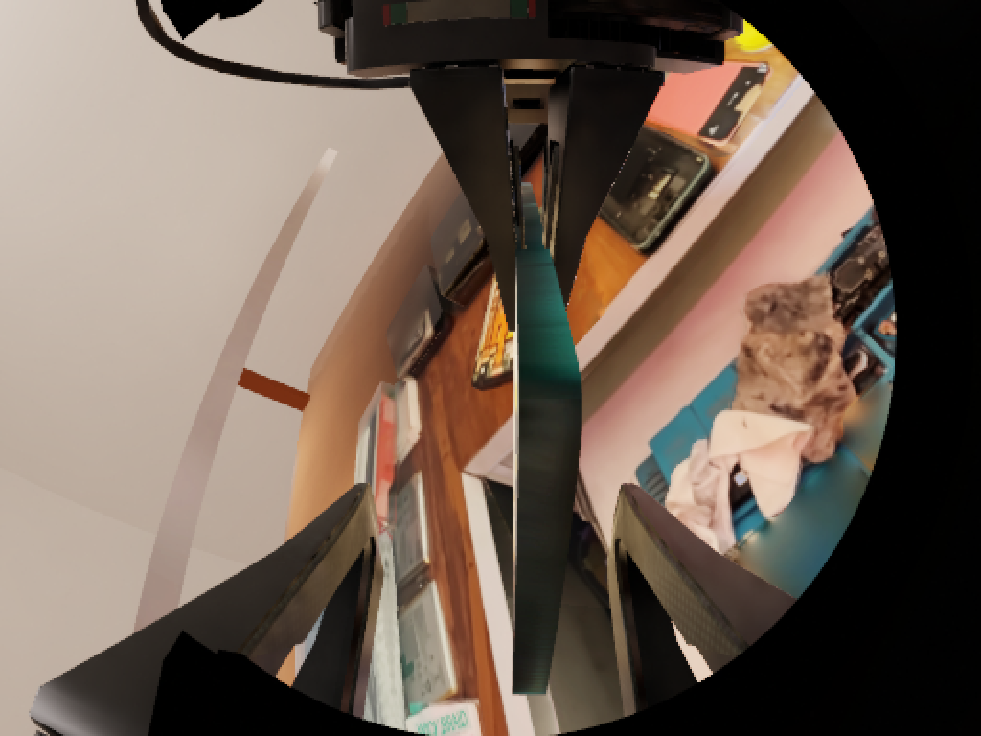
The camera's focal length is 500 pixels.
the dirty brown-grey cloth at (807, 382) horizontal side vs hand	Right
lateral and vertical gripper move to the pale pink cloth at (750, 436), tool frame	Right: 15.8 cm, down: 8.9 cm
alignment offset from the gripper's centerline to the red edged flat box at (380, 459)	Left: 10.7 cm, down: 22.5 cm
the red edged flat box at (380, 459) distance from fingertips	38.1 cm
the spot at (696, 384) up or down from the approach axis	Down
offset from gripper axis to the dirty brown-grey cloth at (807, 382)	Right: 18.8 cm, down: 5.1 cm
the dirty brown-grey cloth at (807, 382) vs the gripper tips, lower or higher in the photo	Higher
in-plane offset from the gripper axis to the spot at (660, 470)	Right: 12.2 cm, down: 15.0 cm
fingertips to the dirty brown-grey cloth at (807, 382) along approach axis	13.9 cm
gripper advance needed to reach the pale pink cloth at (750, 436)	14.0 cm
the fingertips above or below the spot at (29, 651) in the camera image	Above
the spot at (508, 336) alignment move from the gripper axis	Right: 1.3 cm, down: 8.3 cm
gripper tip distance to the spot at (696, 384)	28.5 cm
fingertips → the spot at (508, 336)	27.7 cm
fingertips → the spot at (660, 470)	26.7 cm
